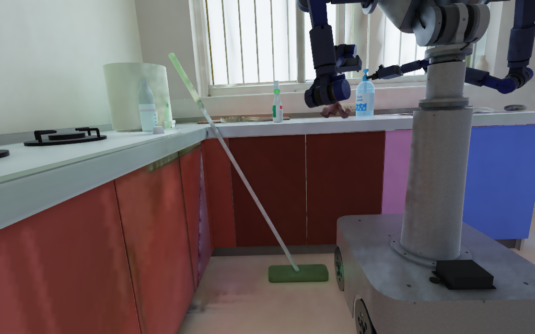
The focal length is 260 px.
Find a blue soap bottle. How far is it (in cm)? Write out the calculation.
Pixel: (368, 104)
Edges: (365, 68), (365, 117)
Span in pixels = 117 - 68 = 49 px
True span: about 27.6 cm
Depth = focal length * true span / span in pixels = 260 * 27.6 / 49 = 146.4 cm
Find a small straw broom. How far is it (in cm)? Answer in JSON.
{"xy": [231, 120], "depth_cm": 163.2}
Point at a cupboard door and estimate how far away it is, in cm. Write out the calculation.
Pixel: (356, 181)
Edges: (306, 188), (381, 187)
Span in pixels = sqrt((381 - 306)^2 + (188 - 187)^2) = 75 px
True span: about 39.5 cm
Depth = focal length * true span / span in pixels = 260 * 39.5 / 75 = 136.9 cm
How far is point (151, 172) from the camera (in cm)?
77.6
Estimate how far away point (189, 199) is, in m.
1.097
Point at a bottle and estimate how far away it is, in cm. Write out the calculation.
Pixel: (149, 109)
Edges: (143, 78), (150, 132)
Span in pixels = sqrt((150 - 143)^2 + (132 - 78)^2) = 54 px
True span: about 22.4 cm
Depth = focal length * true span / span in pixels = 260 * 22.4 / 54 = 107.9 cm
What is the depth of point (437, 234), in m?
0.853
